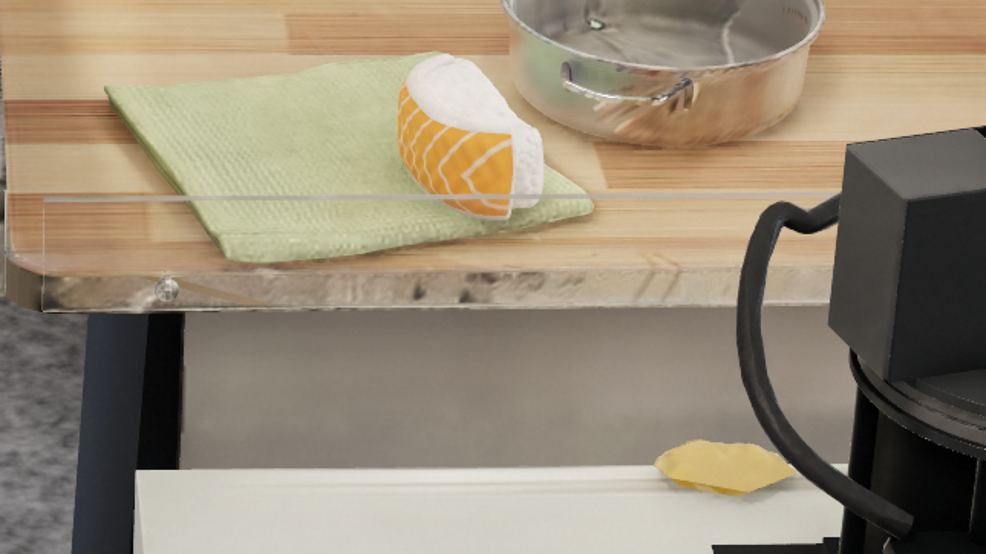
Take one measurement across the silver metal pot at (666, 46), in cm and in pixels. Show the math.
Real size ≈ 9.6 cm
Edges: (510, 60), (825, 13)
Size in the image = sqrt((825 - 510)^2 + (60 - 13)^2) = 318 px
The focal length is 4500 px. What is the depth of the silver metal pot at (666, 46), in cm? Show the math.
Depth = focal length * real size / size in the image = 4500 * 9.6 / 318 = 135.8 cm
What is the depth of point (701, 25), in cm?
139.0
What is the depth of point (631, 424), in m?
1.299
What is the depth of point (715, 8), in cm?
138.7
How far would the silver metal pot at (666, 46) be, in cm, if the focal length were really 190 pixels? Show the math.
Depth = focal length * real size / size in the image = 190 * 9.6 / 318 = 5.7 cm
